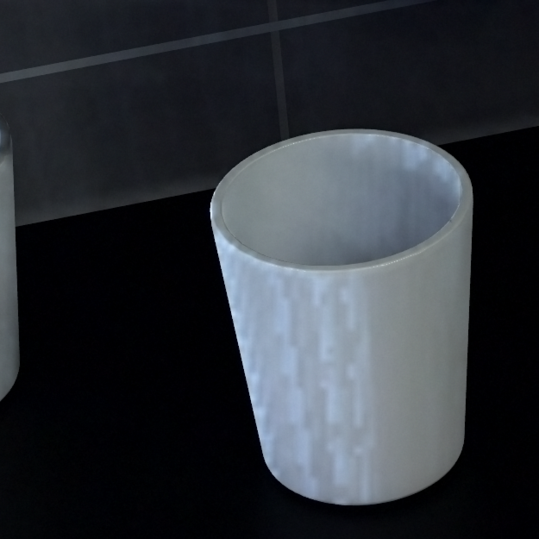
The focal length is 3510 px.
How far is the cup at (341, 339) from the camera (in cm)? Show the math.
True span ≈ 12.3 cm
Edges: (341, 129), (341, 505)
Span in pixels = 505 − 129 = 376 px
Distance from the camera = focal length × true span ÷ span in pixels = 3510 × 12.3 ÷ 376 = 114.8 cm
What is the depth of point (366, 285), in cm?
109.2
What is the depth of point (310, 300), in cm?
109.7
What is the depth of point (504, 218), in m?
1.284
